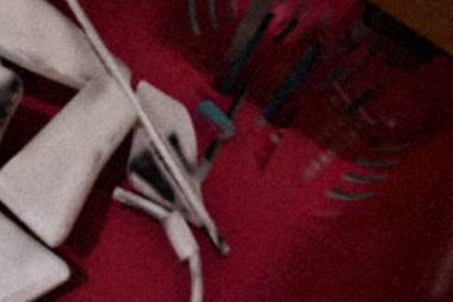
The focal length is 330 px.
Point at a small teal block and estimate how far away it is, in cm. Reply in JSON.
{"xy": [220, 130], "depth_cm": 15.5}
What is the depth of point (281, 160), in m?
0.168
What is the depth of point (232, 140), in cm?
16.2
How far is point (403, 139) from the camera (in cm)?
19.4
